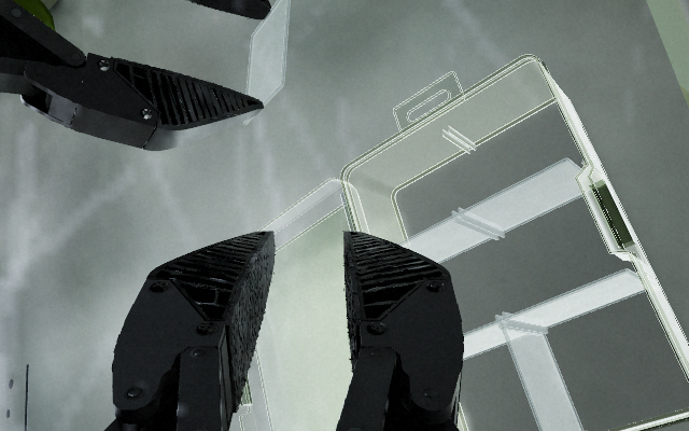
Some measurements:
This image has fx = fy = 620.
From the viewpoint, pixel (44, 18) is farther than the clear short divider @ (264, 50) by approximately 32.6 centimeters.
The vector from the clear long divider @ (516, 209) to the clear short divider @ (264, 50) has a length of 14.3 centimeters.
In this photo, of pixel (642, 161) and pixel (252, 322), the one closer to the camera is pixel (252, 322).
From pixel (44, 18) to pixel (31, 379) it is 35.4 centimeters.
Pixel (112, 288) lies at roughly 52.2 centimeters from the camera.
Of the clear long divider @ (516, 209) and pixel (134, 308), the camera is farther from the clear long divider @ (516, 209).
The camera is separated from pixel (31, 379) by 57.1 centimeters.
